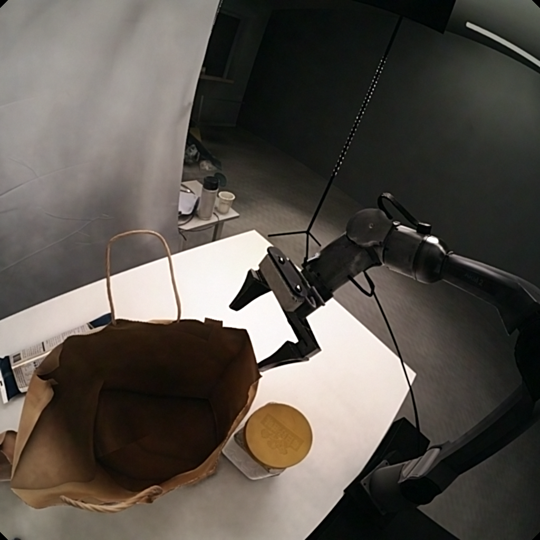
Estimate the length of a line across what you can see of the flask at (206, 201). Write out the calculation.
Physical size ~ 18.7 cm
Edge pixels: (203, 218), (212, 176)
Size in the image = sqrt((212 - 203)**2 + (218 - 176)**2) = 43 px
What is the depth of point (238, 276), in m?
0.703
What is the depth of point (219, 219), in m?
1.136
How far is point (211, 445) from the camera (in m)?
0.370
